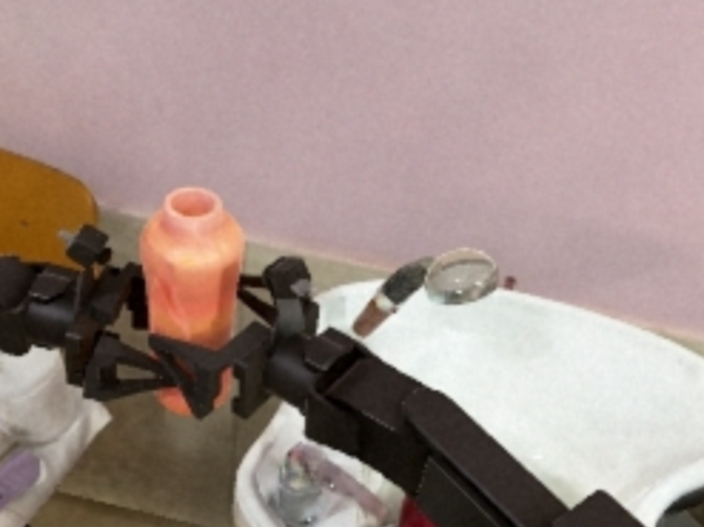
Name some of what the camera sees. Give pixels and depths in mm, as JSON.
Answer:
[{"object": "purple sachet", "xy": [9, 474], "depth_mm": 1319}, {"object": "chrome tap", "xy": [300, 465], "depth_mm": 883}, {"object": "orange bottle", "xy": [180, 286], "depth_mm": 786}]

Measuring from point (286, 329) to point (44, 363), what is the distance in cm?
62.4

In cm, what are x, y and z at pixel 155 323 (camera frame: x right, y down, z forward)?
(-16.7, 5.2, 83.3)

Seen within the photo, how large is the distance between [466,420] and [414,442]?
1.69 inches

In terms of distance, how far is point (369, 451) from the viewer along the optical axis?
2.504 ft

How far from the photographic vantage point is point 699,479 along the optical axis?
104.3cm

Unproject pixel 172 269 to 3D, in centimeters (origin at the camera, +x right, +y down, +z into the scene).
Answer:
(-14.2, 0.6, 77.8)

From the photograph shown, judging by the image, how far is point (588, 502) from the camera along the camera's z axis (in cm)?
65.9

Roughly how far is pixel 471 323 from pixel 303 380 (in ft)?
1.438

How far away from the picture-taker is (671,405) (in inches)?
44.59

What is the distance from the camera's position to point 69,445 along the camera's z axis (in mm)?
1402

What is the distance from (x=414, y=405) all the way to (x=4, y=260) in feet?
1.331

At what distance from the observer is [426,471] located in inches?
28.46

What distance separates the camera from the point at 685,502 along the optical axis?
109.1cm

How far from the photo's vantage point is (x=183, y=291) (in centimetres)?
79.0
